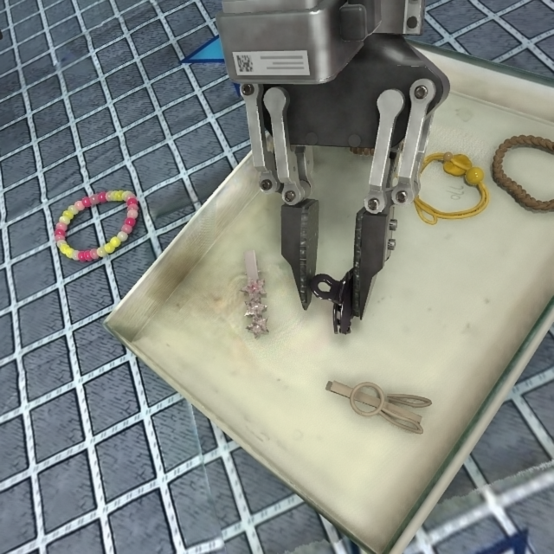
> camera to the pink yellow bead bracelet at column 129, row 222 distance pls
Estimated at 392 mm.
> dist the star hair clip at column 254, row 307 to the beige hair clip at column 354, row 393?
~83 mm
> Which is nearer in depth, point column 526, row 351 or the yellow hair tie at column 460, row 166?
Point column 526, row 351 is nearer the lens.
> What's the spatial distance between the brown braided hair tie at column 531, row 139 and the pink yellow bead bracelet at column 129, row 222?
Around 281 mm.
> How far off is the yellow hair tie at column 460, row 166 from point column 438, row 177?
Roughly 15 mm in a straight line.
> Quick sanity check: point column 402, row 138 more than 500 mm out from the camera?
no
